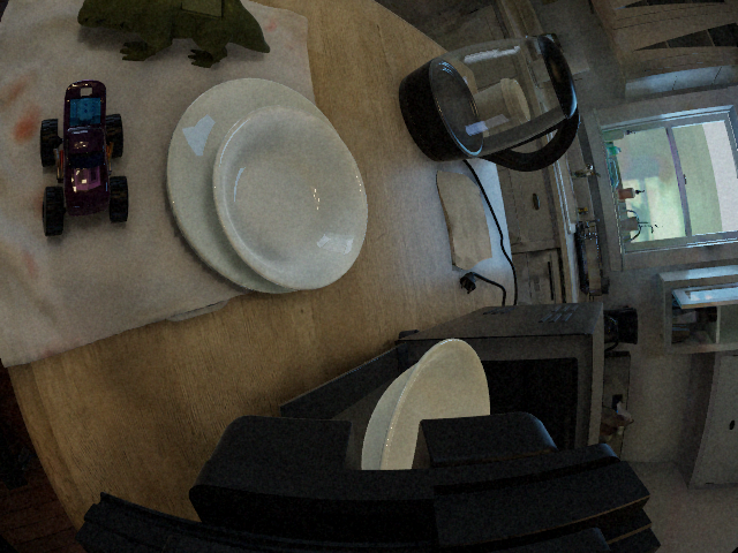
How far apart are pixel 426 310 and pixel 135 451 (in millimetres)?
345

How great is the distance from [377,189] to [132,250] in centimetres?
26.0

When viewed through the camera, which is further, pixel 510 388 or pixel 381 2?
pixel 381 2

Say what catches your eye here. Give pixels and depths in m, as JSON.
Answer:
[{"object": "bowl", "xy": [287, 206], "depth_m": 0.263}, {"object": "toy monster truck", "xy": [91, 180], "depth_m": 0.129}, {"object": "glass electric kettle", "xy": [447, 116], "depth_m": 0.382}]

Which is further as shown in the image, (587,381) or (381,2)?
(381,2)

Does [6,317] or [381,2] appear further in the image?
[381,2]

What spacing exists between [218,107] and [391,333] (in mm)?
274

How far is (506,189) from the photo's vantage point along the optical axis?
1.503 m

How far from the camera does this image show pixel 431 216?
0.454 metres

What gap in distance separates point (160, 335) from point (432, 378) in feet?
0.597

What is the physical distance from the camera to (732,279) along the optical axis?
101.3 cm

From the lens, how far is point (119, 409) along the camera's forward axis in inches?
6.46

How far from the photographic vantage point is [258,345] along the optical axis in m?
0.249

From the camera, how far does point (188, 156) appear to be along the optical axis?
198mm

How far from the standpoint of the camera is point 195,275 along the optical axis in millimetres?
211

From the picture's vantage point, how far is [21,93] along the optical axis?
11.4 centimetres

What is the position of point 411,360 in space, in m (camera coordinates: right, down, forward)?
(0.042, 0.083, 0.335)

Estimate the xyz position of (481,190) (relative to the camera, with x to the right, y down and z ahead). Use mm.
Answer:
(203, -155, 591)
